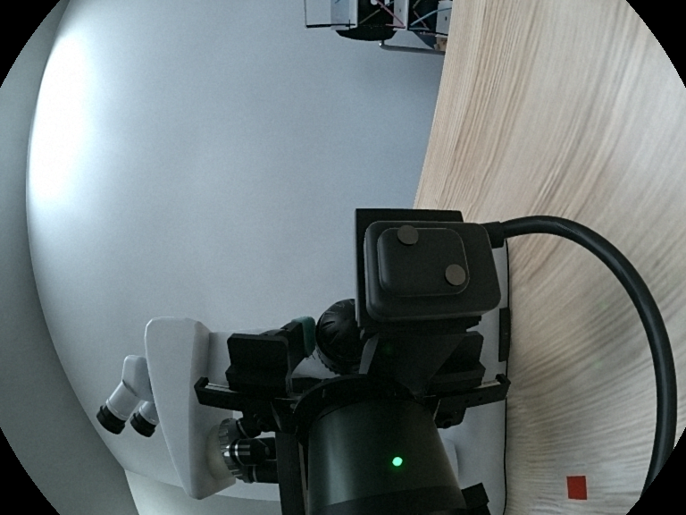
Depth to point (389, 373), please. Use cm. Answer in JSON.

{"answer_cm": 9.5}

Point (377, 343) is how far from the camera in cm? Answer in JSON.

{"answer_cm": 7.8}

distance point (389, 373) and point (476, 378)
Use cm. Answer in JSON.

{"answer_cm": 5.1}

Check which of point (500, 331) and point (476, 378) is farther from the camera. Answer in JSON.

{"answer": "point (500, 331)"}

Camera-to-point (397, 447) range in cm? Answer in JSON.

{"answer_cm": 6.9}

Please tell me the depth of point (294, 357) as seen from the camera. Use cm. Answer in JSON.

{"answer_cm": 16.3}

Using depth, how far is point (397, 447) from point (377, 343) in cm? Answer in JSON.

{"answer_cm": 3.7}

